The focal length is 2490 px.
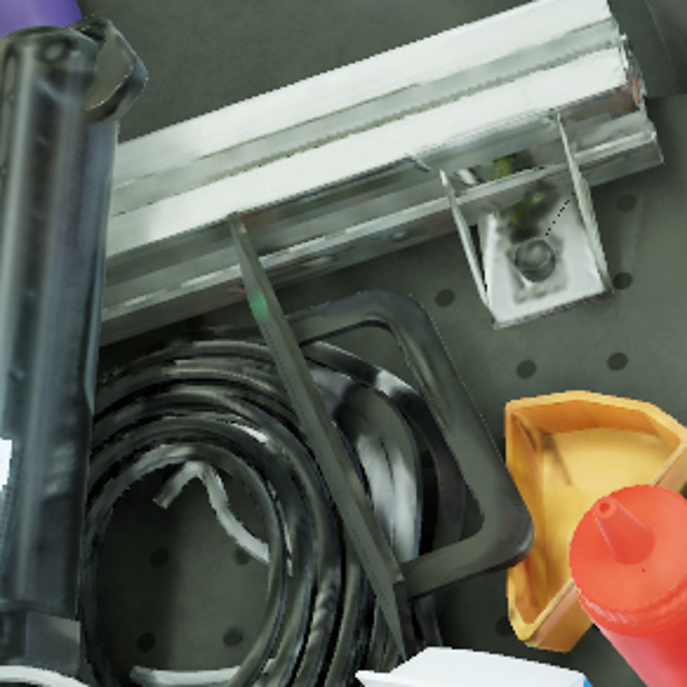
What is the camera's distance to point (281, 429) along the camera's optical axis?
67.3cm

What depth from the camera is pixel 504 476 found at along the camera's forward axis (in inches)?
24.94

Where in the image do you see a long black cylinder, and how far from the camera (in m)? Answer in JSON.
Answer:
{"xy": [22, 387], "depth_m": 0.647}

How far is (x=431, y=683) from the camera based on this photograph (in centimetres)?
52.3

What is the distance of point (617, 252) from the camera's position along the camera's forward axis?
2.259 feet

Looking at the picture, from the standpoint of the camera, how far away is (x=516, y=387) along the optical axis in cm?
67.9

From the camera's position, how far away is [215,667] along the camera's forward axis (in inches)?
26.35

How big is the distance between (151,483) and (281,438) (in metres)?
0.054

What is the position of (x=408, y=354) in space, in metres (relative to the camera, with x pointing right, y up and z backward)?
(0.017, -0.003, -0.656)

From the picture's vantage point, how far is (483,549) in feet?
2.028

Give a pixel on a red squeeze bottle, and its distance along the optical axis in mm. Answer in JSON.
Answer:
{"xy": [678, 605], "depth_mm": 535}

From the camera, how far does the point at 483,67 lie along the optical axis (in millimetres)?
695

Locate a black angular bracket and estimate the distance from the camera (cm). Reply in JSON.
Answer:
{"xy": [394, 594], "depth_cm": 58.7}

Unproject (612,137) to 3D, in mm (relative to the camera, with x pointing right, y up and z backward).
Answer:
(75, 57, -693)
